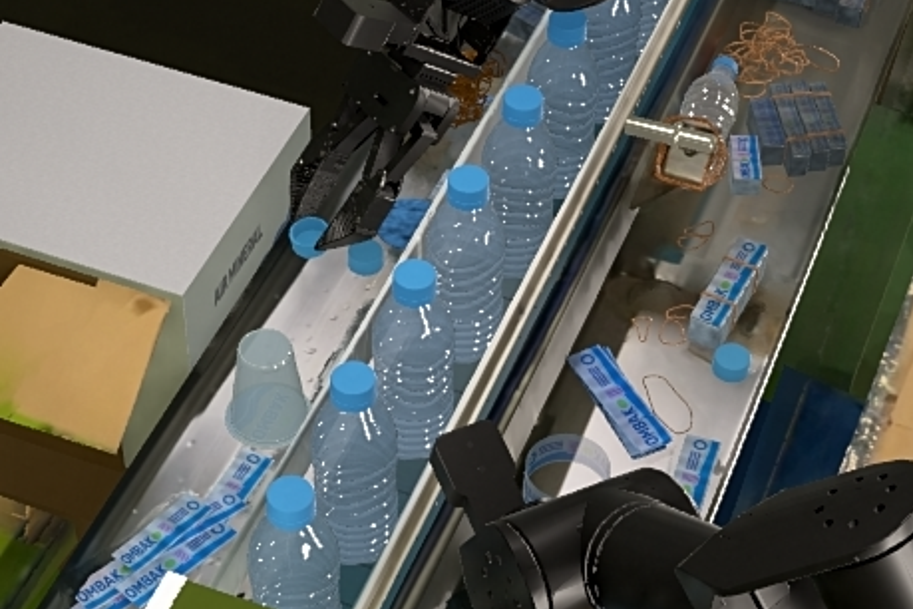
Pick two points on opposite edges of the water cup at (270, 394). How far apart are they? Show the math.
Real size ~ 10.3 cm
Endpoints: (260, 449), (283, 334)
Size in the image = sqrt((283 - 260)**2 + (449 - 334)**2) = 117 px
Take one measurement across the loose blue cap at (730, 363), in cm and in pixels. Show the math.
Real size ~ 3.4 cm
Endpoints: (728, 381), (734, 344)
Size in the image = sqrt((734 - 728)**2 + (381 - 344)**2) = 37 px
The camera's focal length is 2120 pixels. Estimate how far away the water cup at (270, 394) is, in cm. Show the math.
Distance = focal length * real size / size in the image = 2120 * 10.3 / 117 = 186.6 cm
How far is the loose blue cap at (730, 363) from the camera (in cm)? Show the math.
Distance = focal length * real size / size in the image = 2120 * 3.4 / 37 = 194.8 cm
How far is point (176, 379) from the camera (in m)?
1.831
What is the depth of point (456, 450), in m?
1.454
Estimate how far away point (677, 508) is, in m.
1.291
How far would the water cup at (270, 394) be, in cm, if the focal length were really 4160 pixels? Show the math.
Distance = focal length * real size / size in the image = 4160 * 10.3 / 117 = 366.2 cm
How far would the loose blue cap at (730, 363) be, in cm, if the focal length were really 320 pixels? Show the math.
Distance = focal length * real size / size in the image = 320 * 3.4 / 37 = 29.4 cm
